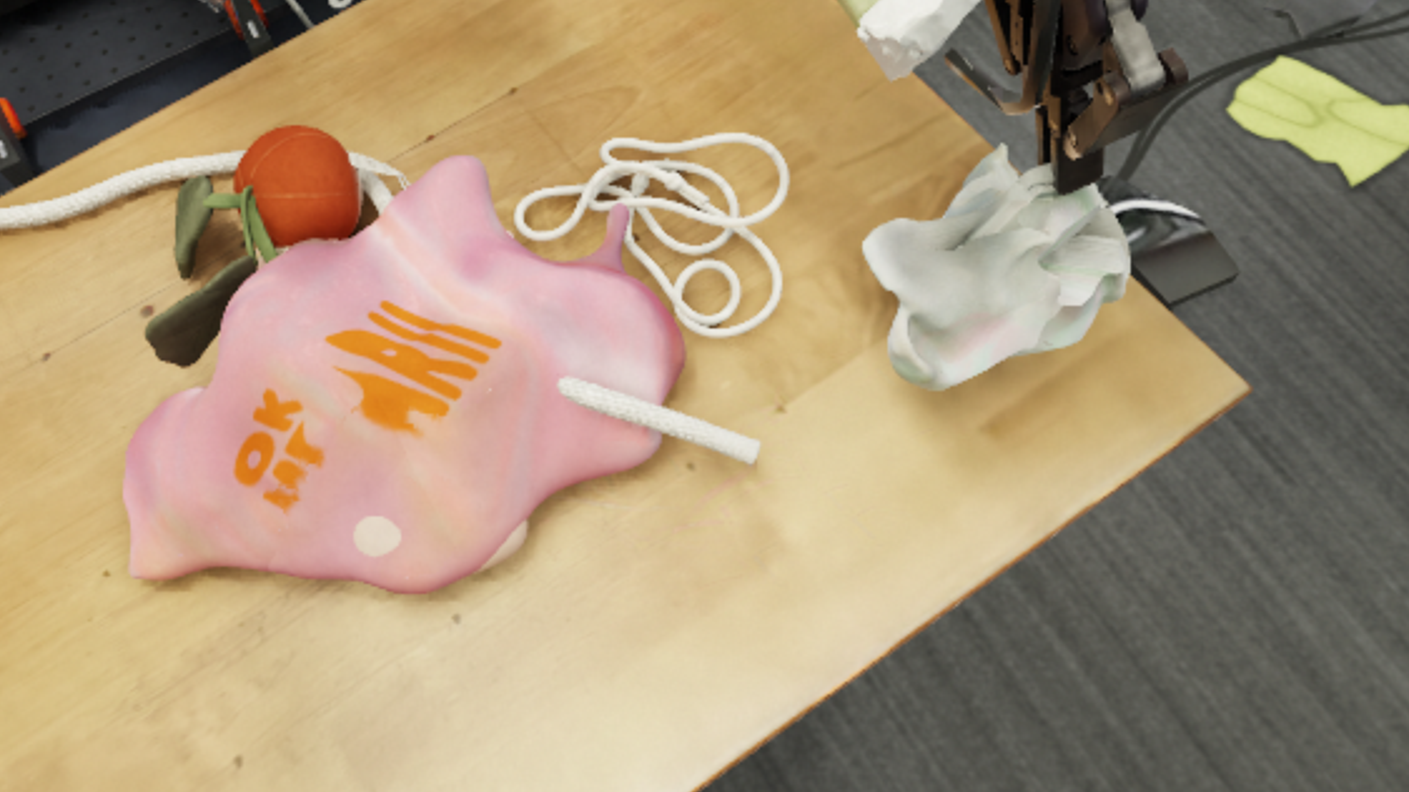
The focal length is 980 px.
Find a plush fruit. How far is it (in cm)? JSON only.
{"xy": [312, 174], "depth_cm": 58.2}
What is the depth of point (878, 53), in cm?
30.8
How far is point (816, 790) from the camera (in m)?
1.321
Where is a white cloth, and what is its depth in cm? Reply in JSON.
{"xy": [966, 271], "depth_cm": 48.7}
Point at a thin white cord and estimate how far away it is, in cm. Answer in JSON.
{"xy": [643, 171], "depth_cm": 61.3}
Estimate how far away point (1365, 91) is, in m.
1.661
